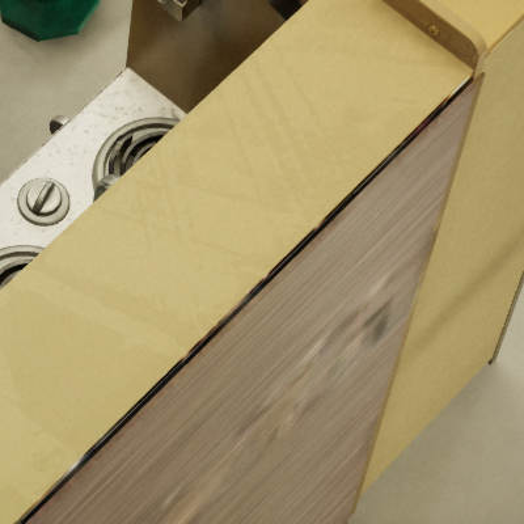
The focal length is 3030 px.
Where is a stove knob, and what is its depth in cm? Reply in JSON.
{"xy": [42, 195], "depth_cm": 304.5}
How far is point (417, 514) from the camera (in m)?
3.543
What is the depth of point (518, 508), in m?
3.553
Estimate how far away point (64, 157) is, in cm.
309.2
